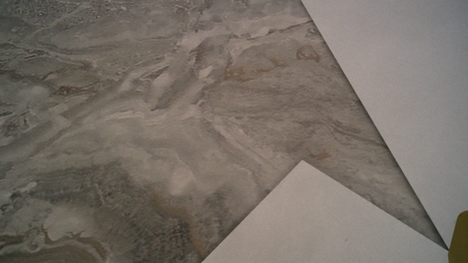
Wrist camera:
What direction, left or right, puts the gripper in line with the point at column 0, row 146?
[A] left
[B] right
[A]

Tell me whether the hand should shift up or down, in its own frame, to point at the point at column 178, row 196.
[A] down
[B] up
[A]

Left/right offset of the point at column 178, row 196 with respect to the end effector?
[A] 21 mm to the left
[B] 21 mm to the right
[A]

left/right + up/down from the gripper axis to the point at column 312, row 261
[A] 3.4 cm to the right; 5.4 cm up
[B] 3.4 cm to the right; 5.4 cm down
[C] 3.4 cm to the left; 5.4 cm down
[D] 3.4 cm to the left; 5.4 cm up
[B]

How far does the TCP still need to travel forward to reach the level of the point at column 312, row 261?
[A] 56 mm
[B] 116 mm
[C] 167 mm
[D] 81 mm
[A]

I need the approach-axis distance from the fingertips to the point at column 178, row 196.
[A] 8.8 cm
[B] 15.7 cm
[A]

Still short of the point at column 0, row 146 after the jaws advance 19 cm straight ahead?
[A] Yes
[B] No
[B]

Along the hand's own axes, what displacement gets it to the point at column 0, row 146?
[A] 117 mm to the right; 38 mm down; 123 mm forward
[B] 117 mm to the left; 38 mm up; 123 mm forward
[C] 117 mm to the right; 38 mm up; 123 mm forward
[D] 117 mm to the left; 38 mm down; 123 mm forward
[D]

